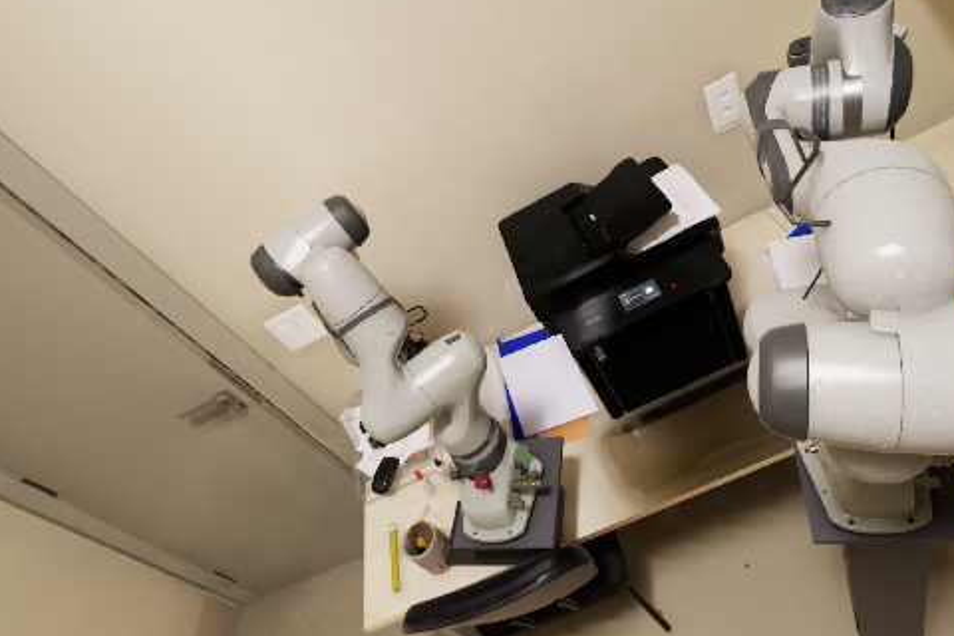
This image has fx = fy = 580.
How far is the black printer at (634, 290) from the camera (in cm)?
139.8
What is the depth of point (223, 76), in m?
1.241
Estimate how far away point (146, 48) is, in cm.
118.2
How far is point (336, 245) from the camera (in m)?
1.022
